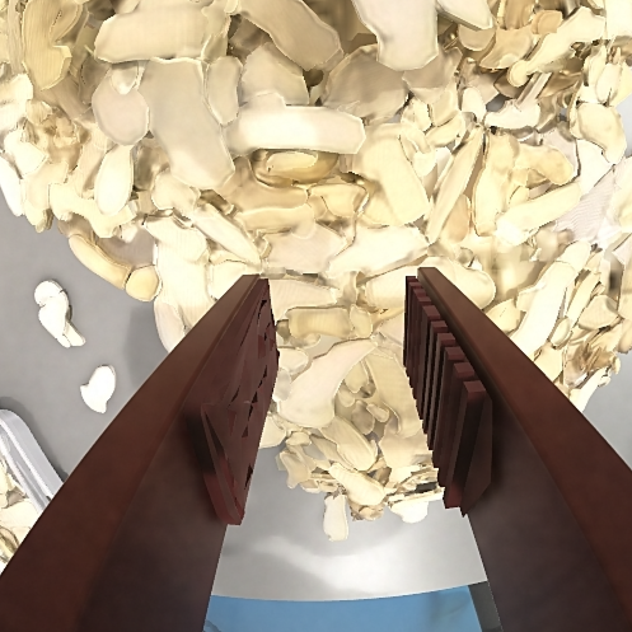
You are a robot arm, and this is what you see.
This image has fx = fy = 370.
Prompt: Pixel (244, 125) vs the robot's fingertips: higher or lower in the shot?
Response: higher

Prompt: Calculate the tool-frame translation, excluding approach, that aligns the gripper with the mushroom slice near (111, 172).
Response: 8.7 cm left, 3.6 cm up

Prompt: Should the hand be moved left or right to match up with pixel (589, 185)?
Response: right

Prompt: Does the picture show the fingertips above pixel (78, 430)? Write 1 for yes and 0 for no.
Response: 1

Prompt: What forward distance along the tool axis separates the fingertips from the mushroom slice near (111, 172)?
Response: 5.6 cm

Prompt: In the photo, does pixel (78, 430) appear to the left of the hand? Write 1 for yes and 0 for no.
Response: 1

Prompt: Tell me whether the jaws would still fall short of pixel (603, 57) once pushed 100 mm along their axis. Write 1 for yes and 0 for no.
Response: 0

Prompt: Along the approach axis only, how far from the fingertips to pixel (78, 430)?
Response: 9.1 cm

